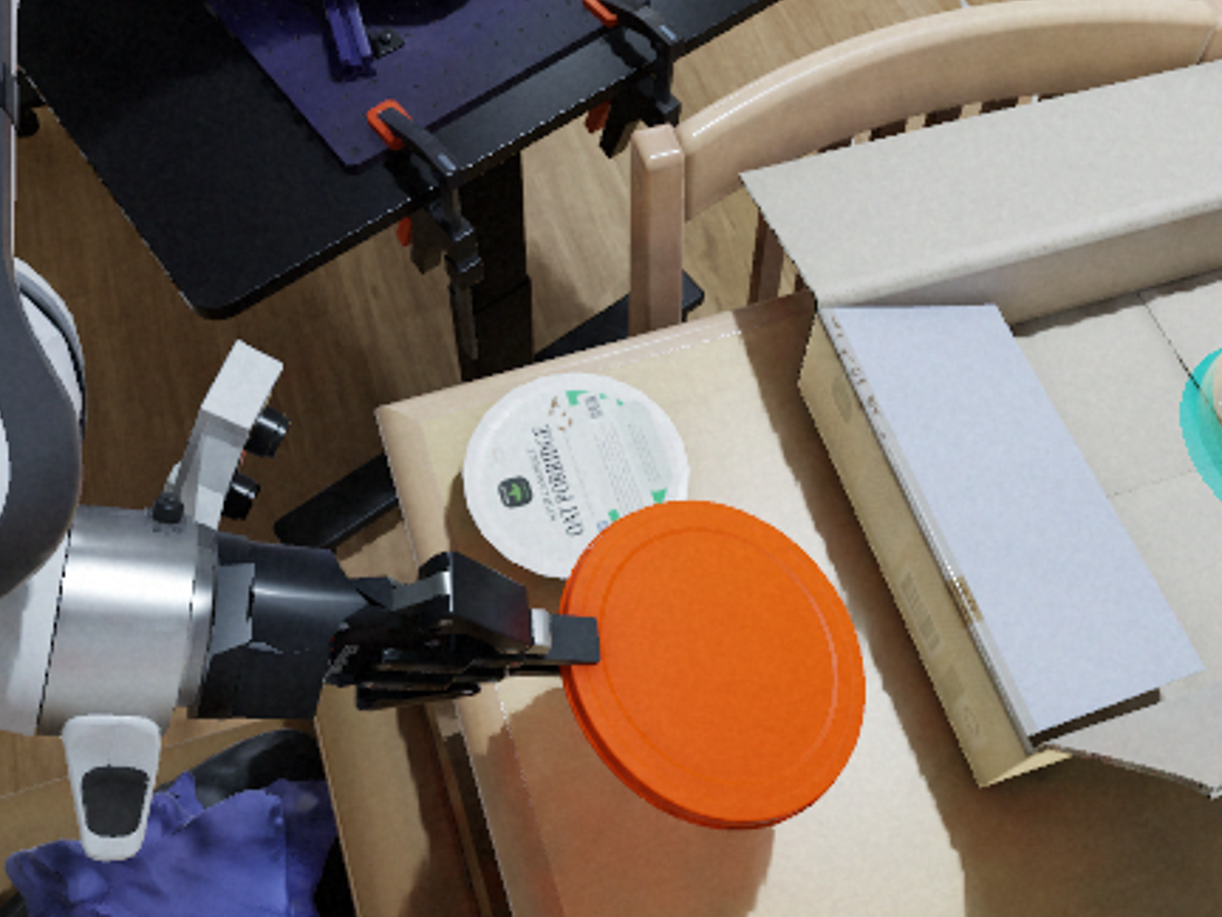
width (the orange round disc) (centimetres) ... 15.7
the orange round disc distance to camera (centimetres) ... 60.9
